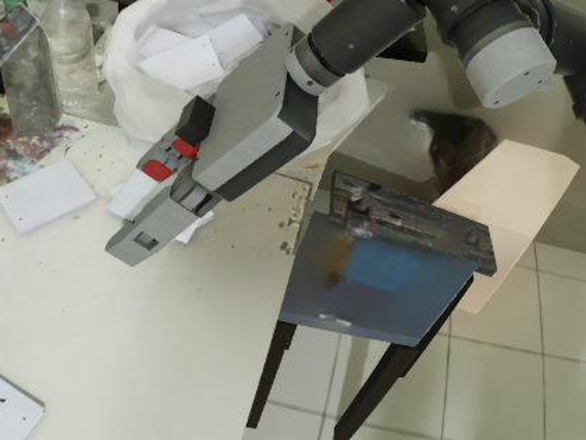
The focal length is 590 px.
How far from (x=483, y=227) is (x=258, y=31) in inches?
25.54

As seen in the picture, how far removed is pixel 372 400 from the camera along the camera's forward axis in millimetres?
1120

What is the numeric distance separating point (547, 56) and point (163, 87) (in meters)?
0.533

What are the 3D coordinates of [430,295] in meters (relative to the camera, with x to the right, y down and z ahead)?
(0.241, 0.134, 1.008)

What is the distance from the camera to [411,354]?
3.166 ft

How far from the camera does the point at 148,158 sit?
65.4 cm

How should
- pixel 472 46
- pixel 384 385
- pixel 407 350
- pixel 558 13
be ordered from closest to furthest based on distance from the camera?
pixel 472 46 → pixel 558 13 → pixel 407 350 → pixel 384 385

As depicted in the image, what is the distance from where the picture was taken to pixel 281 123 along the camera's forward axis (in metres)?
0.440

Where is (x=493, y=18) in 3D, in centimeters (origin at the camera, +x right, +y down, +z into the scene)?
(13.4, -12.6, 35.5)

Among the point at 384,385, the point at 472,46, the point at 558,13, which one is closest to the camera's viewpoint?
the point at 472,46

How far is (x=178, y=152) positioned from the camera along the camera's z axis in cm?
64.5

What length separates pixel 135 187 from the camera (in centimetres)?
74.1

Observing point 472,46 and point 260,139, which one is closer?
point 472,46

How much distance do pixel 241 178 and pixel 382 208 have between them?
66.7cm

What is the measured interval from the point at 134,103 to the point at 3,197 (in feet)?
0.707

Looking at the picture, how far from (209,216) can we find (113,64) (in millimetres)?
266

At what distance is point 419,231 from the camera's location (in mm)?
1107

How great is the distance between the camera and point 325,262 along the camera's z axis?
1004 mm

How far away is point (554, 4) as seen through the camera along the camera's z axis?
1.356ft

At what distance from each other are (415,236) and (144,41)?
23.61 inches

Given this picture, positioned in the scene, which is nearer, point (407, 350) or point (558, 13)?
point (558, 13)

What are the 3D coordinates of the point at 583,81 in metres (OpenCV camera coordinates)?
(0.285, -0.124, 0.515)
